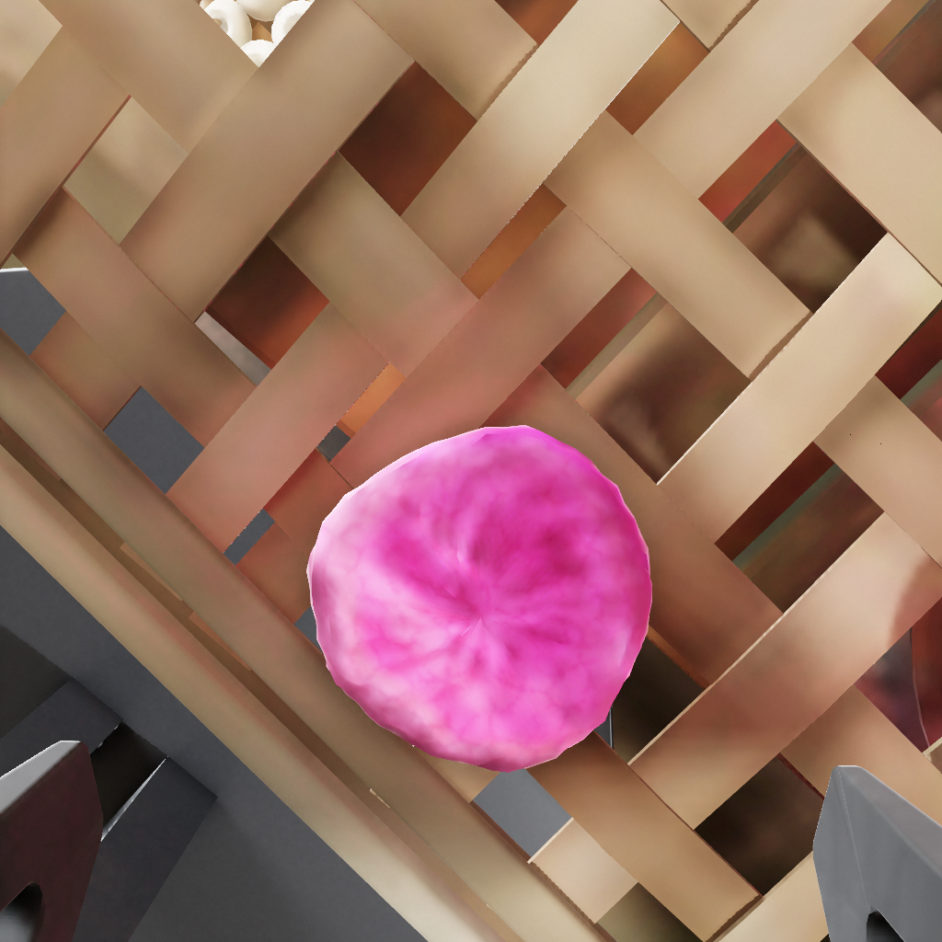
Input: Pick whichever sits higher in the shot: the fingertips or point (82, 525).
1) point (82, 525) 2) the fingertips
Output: 1)
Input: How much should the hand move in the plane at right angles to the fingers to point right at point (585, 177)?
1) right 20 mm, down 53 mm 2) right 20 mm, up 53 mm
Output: 2)
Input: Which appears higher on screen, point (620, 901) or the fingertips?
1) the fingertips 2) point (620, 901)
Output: 1)
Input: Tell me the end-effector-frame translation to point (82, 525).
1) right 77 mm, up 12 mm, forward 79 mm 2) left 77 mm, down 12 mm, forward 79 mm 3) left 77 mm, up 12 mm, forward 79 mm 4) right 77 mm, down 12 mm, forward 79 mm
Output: 2)
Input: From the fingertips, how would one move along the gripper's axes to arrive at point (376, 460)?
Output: left 18 mm, up 3 mm, forward 80 mm
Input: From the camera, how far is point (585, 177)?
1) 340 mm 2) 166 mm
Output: 2)
